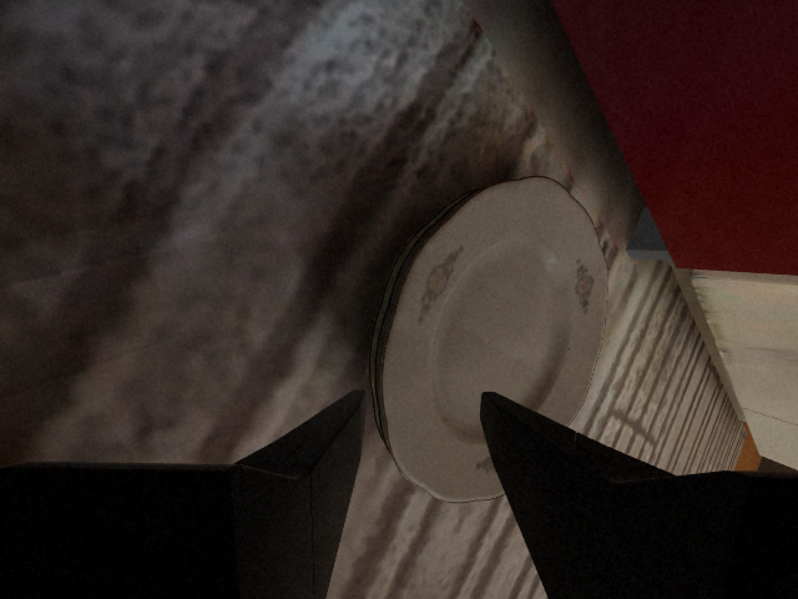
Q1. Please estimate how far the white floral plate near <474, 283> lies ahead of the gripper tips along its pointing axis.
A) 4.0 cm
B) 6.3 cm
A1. B

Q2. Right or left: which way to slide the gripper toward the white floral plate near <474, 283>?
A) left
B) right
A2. B

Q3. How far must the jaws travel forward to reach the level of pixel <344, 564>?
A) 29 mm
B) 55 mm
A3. B

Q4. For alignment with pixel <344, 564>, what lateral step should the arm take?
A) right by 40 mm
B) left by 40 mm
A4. B

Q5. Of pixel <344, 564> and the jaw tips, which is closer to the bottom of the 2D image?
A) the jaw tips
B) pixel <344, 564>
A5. B

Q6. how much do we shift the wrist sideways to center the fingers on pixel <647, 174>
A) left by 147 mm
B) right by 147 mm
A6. B

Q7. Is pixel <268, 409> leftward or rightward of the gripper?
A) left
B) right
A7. A

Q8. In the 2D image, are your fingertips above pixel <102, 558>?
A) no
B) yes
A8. B

